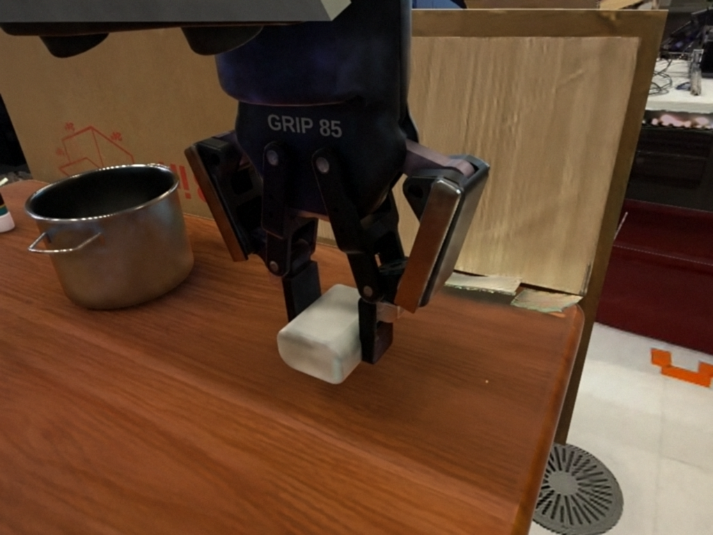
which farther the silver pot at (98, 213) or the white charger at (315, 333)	The silver pot.
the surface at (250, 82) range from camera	17.3 cm.
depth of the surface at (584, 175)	29.4 cm.
